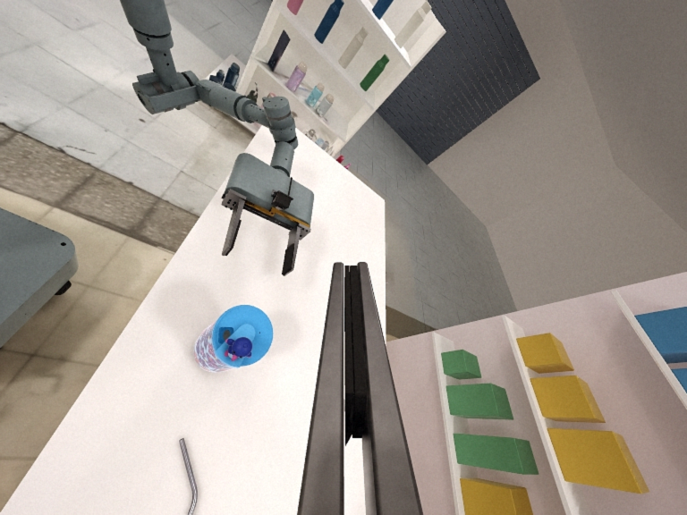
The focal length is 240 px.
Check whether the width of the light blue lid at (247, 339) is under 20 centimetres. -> yes
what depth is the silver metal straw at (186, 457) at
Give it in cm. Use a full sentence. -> The silver metal straw at (186, 457) has a depth from the camera of 32 centimetres.
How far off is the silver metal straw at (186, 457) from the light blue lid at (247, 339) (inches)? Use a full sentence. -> The light blue lid at (247, 339) and the silver metal straw at (186, 457) are 8 inches apart.
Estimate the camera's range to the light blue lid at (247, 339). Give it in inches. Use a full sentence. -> The light blue lid at (247, 339) lies at roughly 11 inches from the camera.
